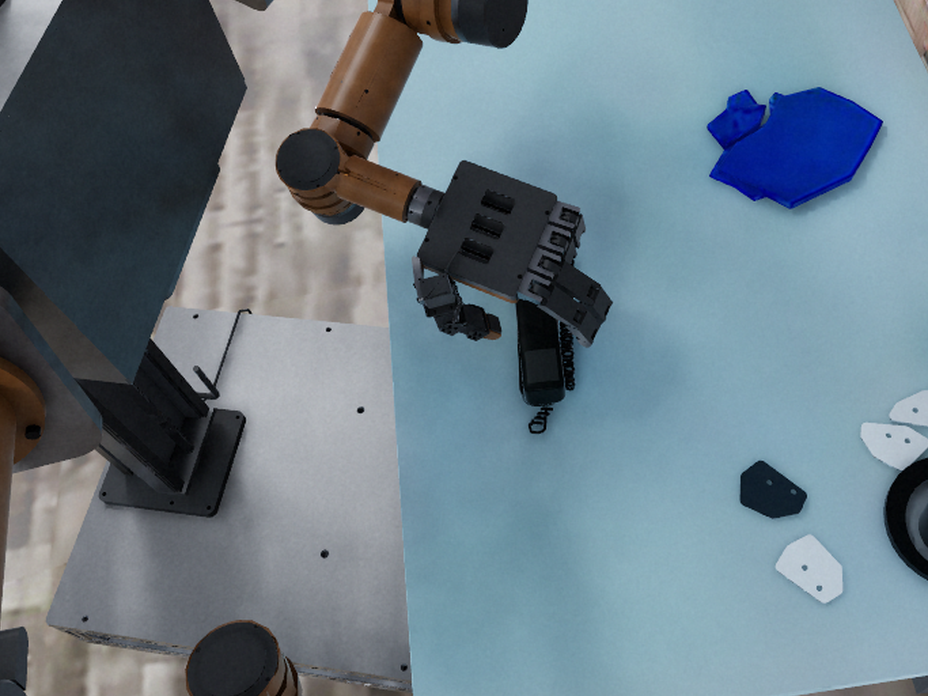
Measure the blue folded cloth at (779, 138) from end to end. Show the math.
Physical span ≈ 19.8 cm
Endpoints: (724, 111), (853, 175)
Apparent span = √((853 − 724)² + (175 − 111)²) = 144 px
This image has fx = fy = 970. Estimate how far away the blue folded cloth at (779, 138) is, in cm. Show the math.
Depth = focal length × physical span ÷ apparent span = 970 × 19.8 ÷ 144 = 133.4 cm
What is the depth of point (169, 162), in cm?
84.1
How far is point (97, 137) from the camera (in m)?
0.732
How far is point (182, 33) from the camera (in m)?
0.845
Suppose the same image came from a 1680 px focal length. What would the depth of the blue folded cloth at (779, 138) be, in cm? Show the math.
Depth = focal length × physical span ÷ apparent span = 1680 × 19.8 ÷ 144 = 231.0 cm
